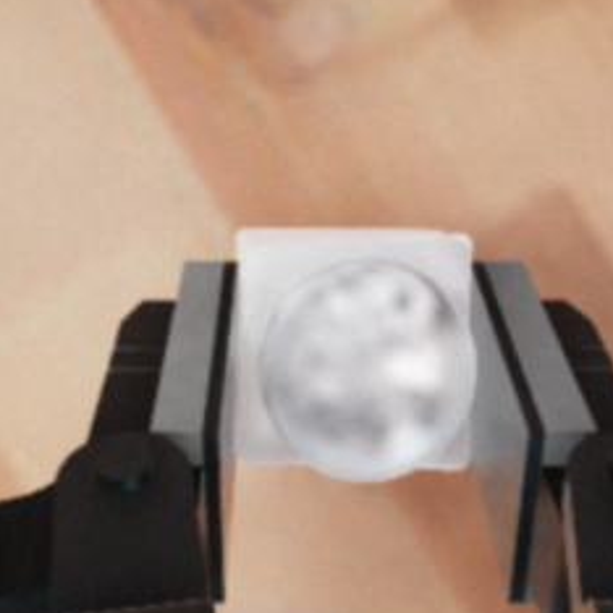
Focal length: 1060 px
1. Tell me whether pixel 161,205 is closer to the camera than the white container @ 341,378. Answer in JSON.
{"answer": false}
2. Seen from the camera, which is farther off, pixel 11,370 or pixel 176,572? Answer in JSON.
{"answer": "pixel 11,370"}
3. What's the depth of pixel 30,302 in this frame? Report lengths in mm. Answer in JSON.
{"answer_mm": 201}
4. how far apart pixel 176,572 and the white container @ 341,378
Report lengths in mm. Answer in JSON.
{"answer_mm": 26}
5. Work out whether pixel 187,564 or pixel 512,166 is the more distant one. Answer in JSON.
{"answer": "pixel 512,166"}
